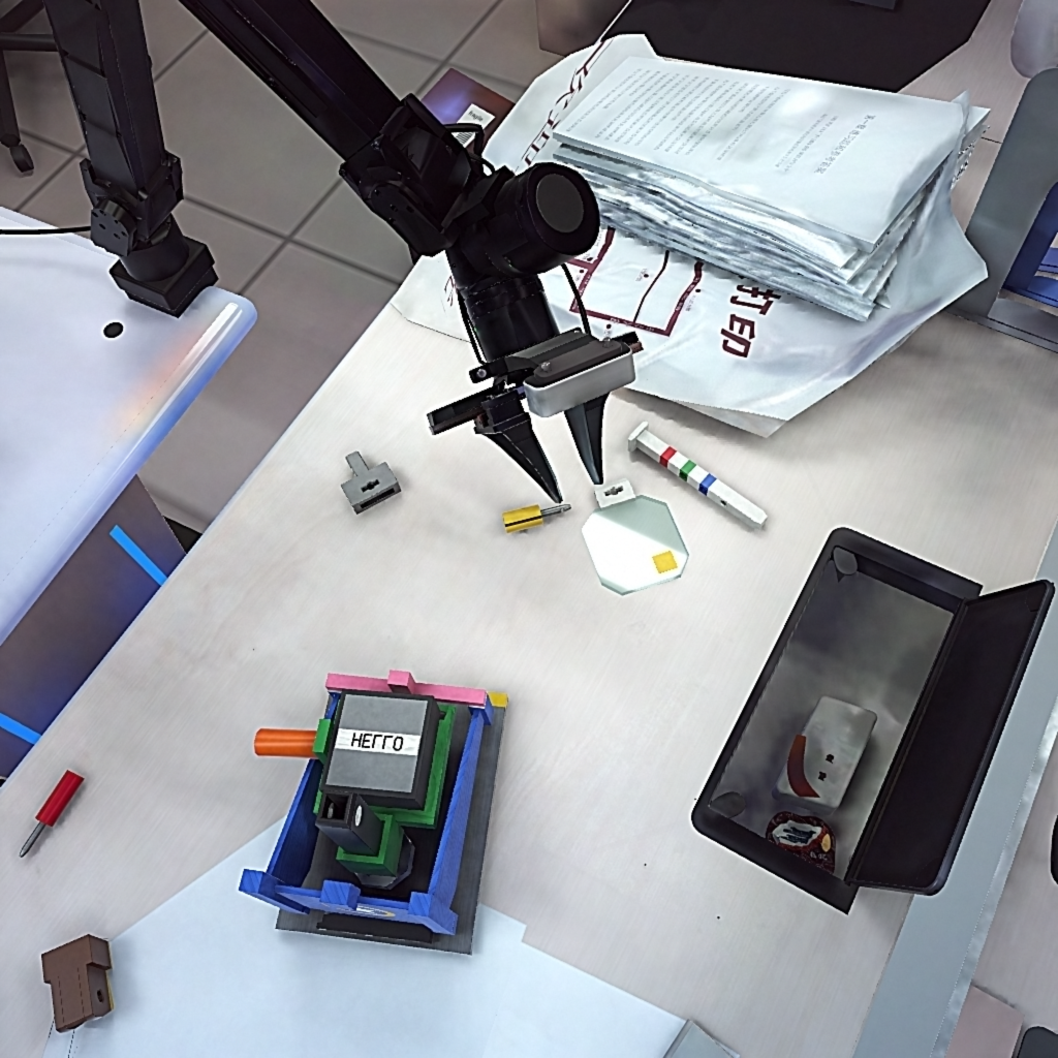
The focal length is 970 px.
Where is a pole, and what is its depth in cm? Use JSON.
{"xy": [693, 471], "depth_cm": 78.0}
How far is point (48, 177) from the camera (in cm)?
215.7
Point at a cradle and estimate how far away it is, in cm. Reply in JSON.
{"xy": [393, 817], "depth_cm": 61.1}
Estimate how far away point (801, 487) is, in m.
0.782
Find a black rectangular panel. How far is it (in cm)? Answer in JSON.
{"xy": [996, 662], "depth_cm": 64.9}
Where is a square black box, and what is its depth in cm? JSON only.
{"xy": [382, 748], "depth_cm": 61.8}
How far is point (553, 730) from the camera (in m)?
0.704
